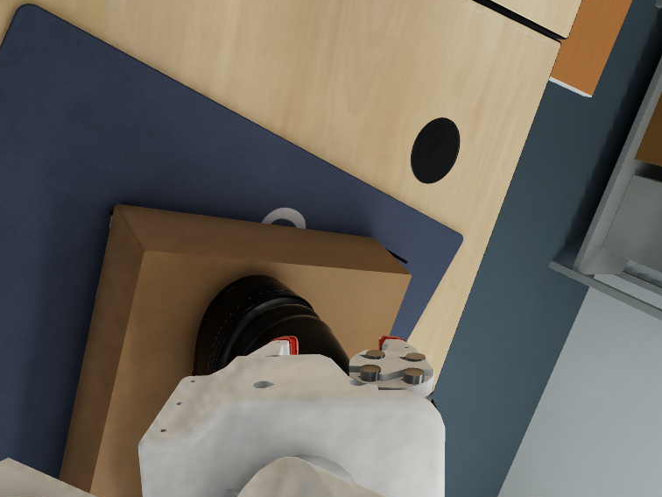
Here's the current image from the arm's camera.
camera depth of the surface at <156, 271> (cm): 27.3
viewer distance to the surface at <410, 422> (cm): 10.7
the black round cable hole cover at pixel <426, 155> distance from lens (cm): 43.2
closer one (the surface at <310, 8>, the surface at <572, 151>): surface at <310, 8>
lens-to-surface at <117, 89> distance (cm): 27.8
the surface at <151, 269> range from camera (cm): 27.1
